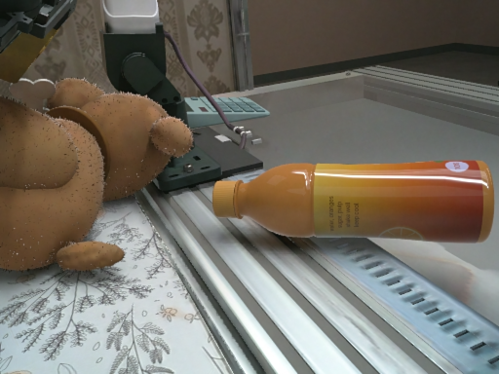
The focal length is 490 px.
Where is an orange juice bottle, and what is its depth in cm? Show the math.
Position in the image: (423, 186)
Edges: (233, 202), (494, 202)
Size in pixels = 494 - 233 = 261 px
Real size ≈ 18.7 cm
Distance = focal length · real size / size in pixels = 490 · 18.7 / 261 = 35.1 cm
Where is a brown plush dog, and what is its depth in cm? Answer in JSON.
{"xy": [117, 155], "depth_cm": 44.4}
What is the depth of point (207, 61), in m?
0.904
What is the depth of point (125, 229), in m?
0.435
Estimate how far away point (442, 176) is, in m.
0.341
